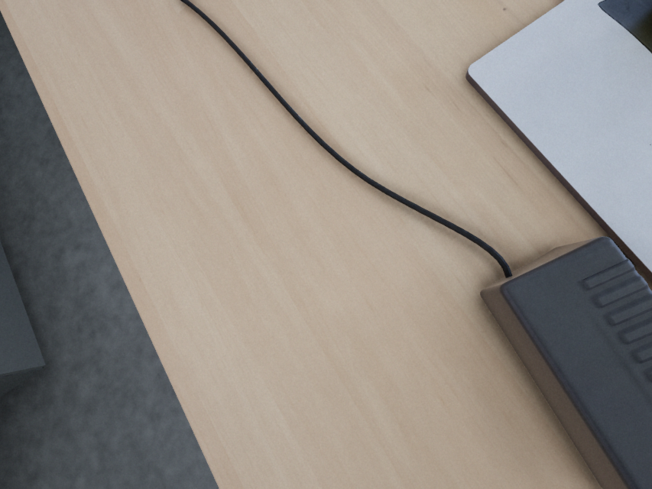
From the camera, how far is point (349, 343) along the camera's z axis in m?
0.203

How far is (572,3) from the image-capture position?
0.210 meters

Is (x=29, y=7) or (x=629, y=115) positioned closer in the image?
(x=629, y=115)

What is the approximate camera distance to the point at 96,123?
0.875 ft

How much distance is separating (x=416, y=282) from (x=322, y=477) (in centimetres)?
13.6

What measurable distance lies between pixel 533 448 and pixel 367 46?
0.288m

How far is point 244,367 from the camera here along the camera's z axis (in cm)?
21.2

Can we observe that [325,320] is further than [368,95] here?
No

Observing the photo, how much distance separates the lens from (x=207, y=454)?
20.6cm

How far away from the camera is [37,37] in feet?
0.967

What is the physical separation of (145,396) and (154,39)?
1.081 metres

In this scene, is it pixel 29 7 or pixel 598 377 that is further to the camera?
pixel 29 7

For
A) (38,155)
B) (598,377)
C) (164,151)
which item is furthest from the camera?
(38,155)

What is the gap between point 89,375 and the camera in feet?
3.430

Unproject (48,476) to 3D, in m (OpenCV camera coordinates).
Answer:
(-0.901, 0.754, 1.011)

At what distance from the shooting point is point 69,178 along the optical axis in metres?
1.193

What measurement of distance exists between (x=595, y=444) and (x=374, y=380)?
10.9 cm

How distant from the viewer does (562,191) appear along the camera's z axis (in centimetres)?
19.7

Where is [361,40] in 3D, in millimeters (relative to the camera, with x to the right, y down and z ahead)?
(28, -157, 238)

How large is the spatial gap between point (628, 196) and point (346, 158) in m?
0.175

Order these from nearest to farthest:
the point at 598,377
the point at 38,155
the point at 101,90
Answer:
the point at 598,377 → the point at 101,90 → the point at 38,155

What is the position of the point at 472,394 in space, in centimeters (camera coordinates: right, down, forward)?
(8.9, 9.1, 18.7)

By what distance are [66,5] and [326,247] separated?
34.6 cm
